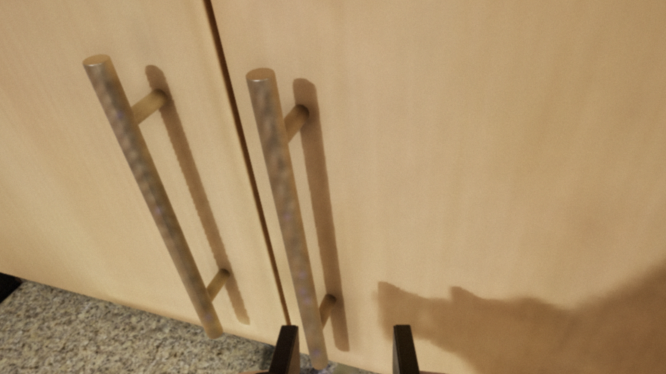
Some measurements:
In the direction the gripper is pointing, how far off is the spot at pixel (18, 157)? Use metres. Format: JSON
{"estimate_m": 0.157}
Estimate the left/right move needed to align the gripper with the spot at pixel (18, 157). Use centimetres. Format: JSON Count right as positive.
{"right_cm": -23.7}
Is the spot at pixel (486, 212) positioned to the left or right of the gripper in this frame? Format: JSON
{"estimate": "right"}
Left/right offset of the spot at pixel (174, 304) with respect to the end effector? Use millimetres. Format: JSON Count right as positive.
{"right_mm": -152}
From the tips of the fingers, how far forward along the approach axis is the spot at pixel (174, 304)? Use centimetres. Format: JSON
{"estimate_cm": 19.4}
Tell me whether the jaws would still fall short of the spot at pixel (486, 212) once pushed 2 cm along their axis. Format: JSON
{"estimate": true}
